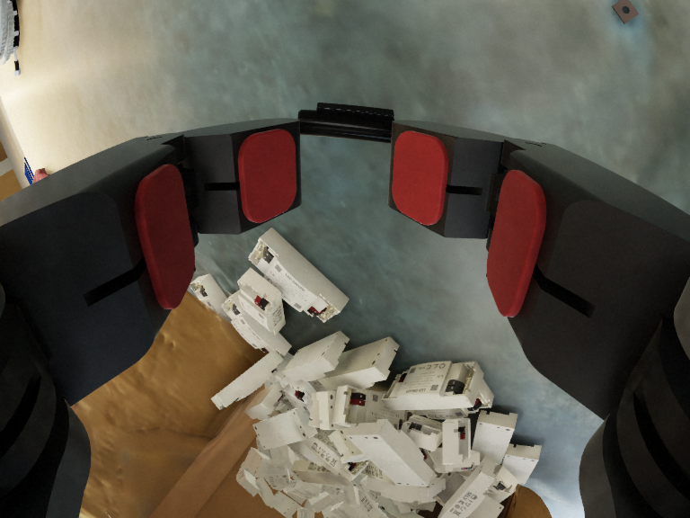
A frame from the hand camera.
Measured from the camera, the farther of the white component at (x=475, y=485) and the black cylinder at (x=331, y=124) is the white component.
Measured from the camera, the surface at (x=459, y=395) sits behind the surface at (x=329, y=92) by 5.1 cm.
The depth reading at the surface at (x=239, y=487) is 63.1 cm.
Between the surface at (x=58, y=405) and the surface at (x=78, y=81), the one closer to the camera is the surface at (x=58, y=405).
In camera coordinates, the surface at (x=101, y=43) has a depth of 26.0 cm.
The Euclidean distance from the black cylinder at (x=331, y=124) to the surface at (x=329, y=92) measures 6.7 cm.
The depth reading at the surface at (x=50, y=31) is 29.1 cm.
